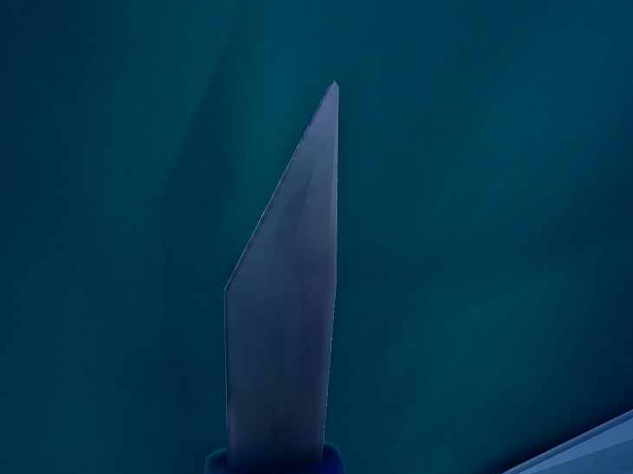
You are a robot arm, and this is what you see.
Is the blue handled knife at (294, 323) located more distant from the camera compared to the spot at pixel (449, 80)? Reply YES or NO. NO
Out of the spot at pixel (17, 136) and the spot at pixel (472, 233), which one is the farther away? the spot at pixel (472, 233)
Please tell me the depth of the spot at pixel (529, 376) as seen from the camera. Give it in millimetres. 149mm
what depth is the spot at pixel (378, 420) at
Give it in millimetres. 149mm
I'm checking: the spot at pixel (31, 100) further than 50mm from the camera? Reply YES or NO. YES
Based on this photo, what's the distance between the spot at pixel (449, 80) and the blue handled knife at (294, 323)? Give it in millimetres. 44mm
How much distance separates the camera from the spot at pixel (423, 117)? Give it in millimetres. 110mm
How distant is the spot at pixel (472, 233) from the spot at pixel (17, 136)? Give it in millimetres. 66mm
